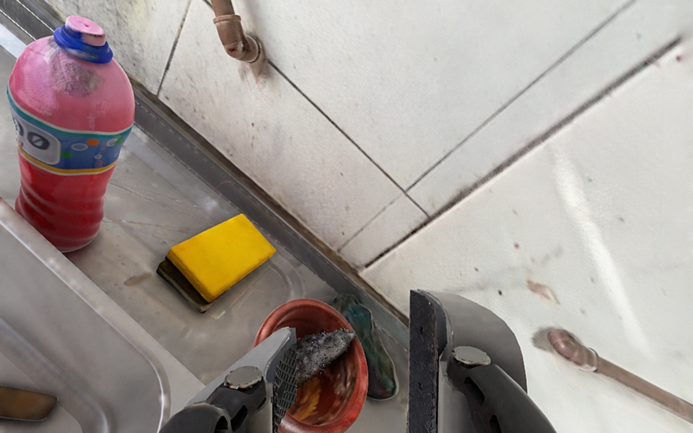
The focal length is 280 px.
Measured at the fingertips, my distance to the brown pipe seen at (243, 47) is 0.344 m.
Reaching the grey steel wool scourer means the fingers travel 0.039 m to the left, 0.101 m down and 0.179 m forward.
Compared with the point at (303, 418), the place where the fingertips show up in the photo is higher.
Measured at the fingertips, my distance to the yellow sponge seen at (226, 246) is 0.288 m.
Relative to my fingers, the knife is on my left.
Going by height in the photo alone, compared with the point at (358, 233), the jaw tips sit lower.
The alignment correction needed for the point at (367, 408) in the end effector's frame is 0.027 m to the right and 0.229 m down.
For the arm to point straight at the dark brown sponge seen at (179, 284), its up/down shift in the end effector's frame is 0.040 m down.
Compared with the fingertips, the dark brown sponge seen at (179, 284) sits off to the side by 0.192 m to the left.
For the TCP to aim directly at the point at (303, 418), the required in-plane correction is 0.046 m to the left and 0.169 m down.
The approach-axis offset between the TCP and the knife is 0.088 m.
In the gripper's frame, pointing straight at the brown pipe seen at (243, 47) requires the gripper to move up.
